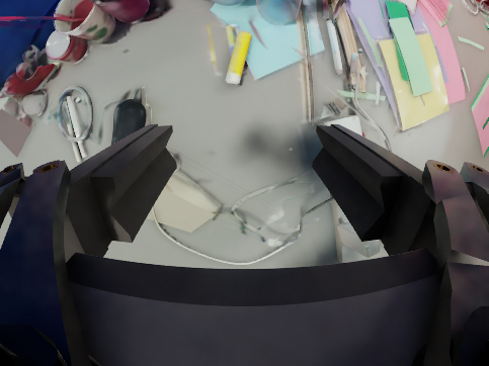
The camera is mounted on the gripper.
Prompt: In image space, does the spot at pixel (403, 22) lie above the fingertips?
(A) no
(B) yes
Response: B

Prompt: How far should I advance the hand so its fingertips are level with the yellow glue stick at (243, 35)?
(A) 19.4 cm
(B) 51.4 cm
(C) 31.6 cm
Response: A

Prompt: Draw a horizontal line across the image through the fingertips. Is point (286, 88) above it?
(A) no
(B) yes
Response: B

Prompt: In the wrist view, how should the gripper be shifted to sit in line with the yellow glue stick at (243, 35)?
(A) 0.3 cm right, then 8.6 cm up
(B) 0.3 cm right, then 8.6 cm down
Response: A

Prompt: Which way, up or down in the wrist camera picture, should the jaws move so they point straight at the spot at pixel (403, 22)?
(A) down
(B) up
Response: B

